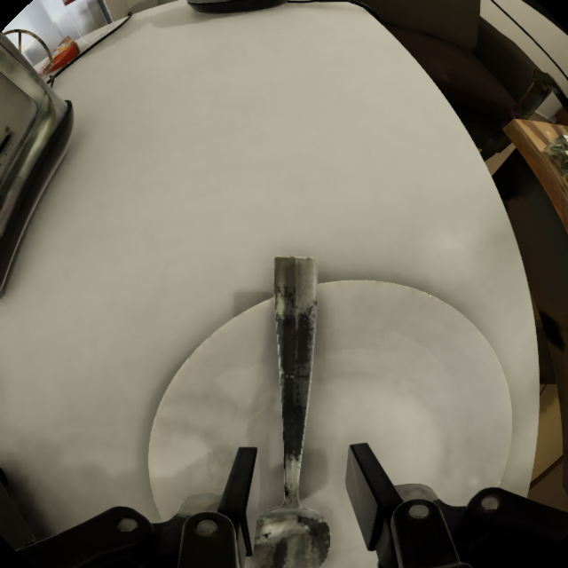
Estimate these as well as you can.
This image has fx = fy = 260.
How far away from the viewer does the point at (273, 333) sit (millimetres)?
96 mm
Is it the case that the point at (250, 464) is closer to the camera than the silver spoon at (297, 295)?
Yes
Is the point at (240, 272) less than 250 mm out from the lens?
Yes
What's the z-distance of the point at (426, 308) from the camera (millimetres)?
96 mm
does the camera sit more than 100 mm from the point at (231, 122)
Yes
